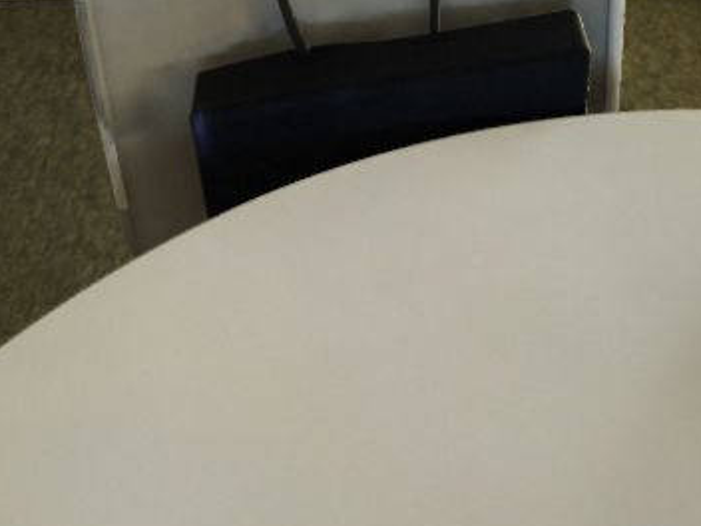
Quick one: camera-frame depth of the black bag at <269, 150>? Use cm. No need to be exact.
Roughly 80 cm.
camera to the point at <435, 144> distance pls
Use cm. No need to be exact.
Roughly 75 cm.
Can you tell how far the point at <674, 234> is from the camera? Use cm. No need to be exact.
Roughly 68 cm.
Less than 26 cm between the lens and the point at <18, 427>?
Nope.
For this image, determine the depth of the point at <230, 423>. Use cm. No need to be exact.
Roughly 62 cm.
